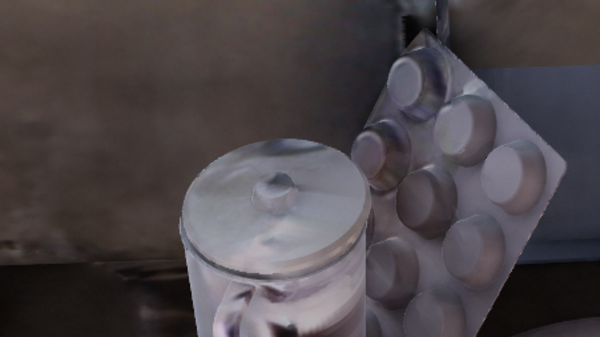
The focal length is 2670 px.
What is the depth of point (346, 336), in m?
2.264
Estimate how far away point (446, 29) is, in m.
2.403
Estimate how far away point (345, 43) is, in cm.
242.0
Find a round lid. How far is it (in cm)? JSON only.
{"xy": [286, 227], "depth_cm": 219.8}
